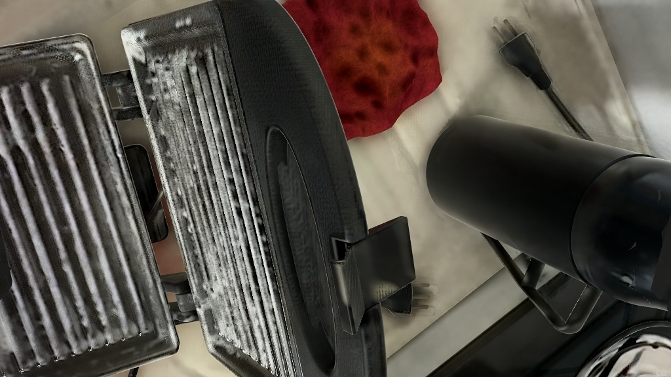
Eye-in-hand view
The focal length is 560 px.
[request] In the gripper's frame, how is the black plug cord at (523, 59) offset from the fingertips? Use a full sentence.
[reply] In the end effector's own frame, reaching the black plug cord at (523, 59) takes a move of 14.1 cm right, 6.2 cm down and 39.2 cm forward.
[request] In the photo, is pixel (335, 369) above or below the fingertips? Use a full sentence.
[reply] Pixel (335, 369) appears below the fingertips in the photo.
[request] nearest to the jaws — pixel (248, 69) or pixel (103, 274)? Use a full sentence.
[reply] Relative to the fingertips, the closer of pixel (248, 69) and pixel (103, 274) is pixel (248, 69).
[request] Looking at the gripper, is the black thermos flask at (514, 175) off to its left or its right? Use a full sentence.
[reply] Relative to the gripper, the black thermos flask at (514, 175) is on the right.
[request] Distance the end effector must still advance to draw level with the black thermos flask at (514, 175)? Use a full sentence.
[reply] The approach depth from the fingertips to the black thermos flask at (514, 175) is about 27.9 cm.
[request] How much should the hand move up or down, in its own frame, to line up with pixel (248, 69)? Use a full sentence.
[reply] The up/down offset of pixel (248, 69) from the tool axis, in the end effector's frame, is 1.8 cm down.
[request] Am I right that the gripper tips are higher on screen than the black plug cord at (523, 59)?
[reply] No.
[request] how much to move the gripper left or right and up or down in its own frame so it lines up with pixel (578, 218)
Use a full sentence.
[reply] The alignment correction needed for pixel (578, 218) in the gripper's frame is 13.1 cm right and 11.3 cm down.
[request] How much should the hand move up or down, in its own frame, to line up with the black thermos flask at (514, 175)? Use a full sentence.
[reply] The up/down move of the end effector in its own frame that lines it up with the black thermos flask at (514, 175) is 11.3 cm down.
